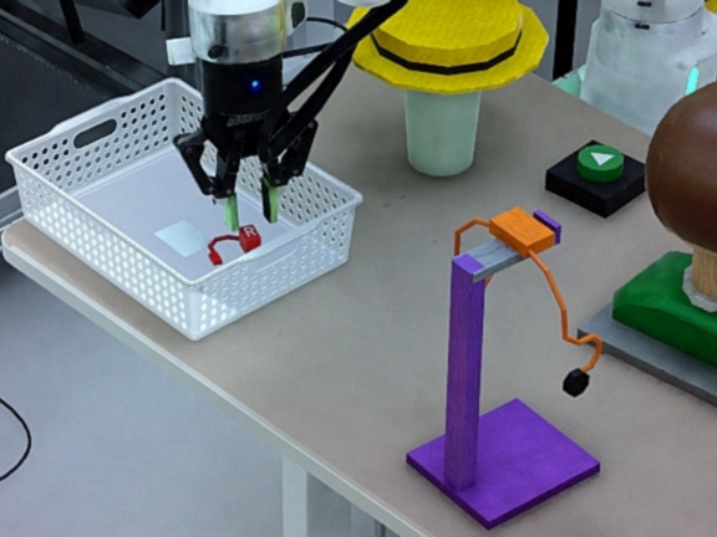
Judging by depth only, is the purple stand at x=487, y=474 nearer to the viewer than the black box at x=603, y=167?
Yep
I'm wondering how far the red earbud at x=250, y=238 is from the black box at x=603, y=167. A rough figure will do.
1 ft
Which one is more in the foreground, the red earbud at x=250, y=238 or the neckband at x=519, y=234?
The neckband
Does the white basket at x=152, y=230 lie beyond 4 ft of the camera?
Yep
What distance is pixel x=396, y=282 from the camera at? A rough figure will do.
8 ft
